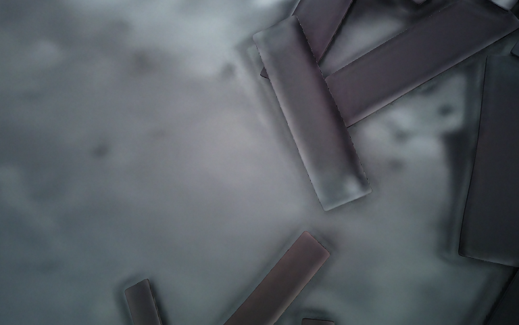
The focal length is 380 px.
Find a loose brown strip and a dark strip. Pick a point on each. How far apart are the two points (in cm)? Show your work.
Loose brown strip: at (305, 262), depth ≈ 12.0 cm
Dark strip: at (459, 25), depth ≈ 12.4 cm
Offset in the image plane ≈ 9.0 cm
Depth offset = 12.4 - 12.0 = 0.4 cm
Total distance = sqrt(offset in the image plane^2 + depth offset^2) = sqrt(9.0^2 + 0.4^2) = 9.0 cm
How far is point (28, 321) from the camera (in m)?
0.141
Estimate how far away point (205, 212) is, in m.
0.133
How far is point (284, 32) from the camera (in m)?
0.131
